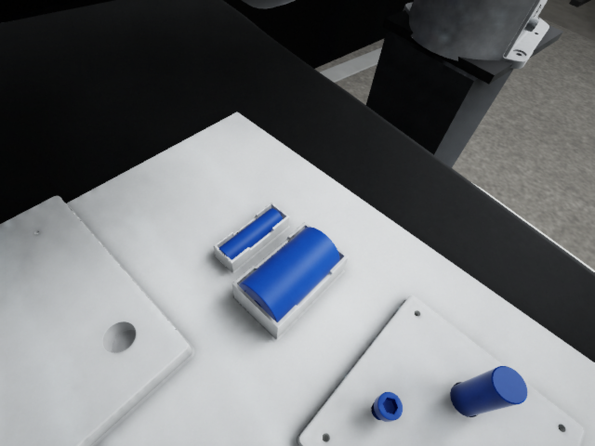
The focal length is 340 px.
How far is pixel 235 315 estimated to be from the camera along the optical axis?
0.212 metres

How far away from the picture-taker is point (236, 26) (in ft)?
1.451

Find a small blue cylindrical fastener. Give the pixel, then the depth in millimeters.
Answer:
(388,409), 168 millimeters

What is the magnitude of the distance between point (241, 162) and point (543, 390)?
261mm

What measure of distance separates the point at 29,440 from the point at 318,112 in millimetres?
322

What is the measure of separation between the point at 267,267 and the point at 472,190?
0.208 metres

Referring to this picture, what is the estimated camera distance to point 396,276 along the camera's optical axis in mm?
238

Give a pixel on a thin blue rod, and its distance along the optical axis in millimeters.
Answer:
(248, 233), 231 millimeters

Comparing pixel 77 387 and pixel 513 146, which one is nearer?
pixel 77 387

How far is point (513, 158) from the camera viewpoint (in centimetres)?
152.6

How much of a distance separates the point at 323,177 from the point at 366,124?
9.6cm

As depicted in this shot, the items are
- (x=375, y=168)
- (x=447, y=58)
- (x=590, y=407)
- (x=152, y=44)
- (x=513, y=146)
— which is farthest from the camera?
(x=513, y=146)

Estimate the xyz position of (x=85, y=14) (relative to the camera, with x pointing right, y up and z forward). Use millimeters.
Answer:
(-266, 263, 429)

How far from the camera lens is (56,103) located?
32.5cm

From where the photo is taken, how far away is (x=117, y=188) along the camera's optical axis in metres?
0.264

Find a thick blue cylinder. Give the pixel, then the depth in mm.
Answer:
(284,276), 195 mm

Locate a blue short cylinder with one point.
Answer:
(502,386)

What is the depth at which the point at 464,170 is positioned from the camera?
145.4cm

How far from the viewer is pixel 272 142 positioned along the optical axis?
1.011 ft

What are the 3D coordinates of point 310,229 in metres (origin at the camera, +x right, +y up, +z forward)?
(0.008, -0.004, 0.219)
